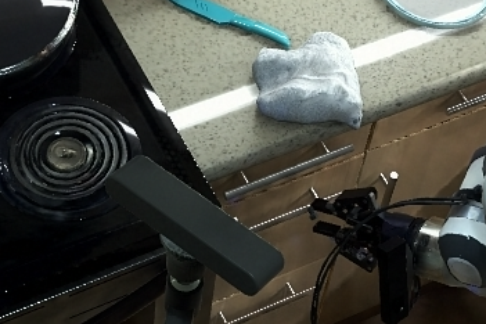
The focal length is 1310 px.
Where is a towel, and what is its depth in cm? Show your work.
Pixel: (313, 97)
Opposite edges: (260, 91), (358, 78)
Size in the image = sqrt((358 - 260)**2 + (91 - 78)**2) = 99 px
Actual size ~ 13.3 cm
Depth = focal length * actual size / size in the image = 1310 * 13.3 / 99 = 176.0 cm
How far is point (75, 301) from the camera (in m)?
1.607
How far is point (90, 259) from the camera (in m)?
1.551
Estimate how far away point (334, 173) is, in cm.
195.6
